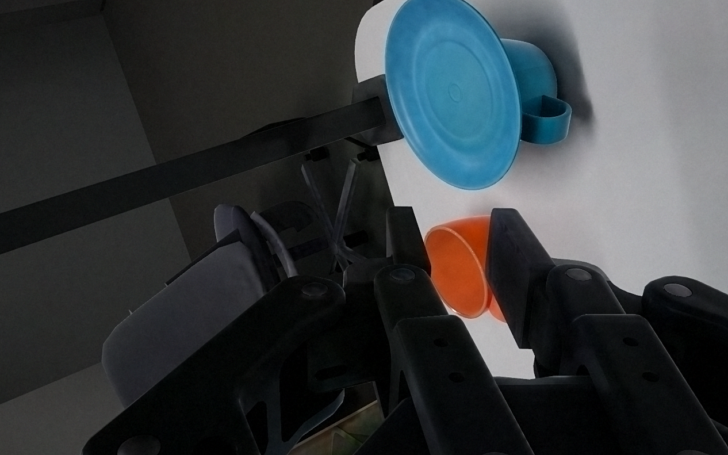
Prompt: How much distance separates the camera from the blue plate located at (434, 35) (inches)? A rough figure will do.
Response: 12 inches

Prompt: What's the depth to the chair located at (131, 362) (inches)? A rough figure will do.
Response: 62 inches

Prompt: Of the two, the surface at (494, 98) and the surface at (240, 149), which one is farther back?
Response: the surface at (240, 149)

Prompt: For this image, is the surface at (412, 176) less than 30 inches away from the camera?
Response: yep

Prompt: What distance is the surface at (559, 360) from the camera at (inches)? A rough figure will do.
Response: 5 inches

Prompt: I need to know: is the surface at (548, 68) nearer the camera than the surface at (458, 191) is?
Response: yep

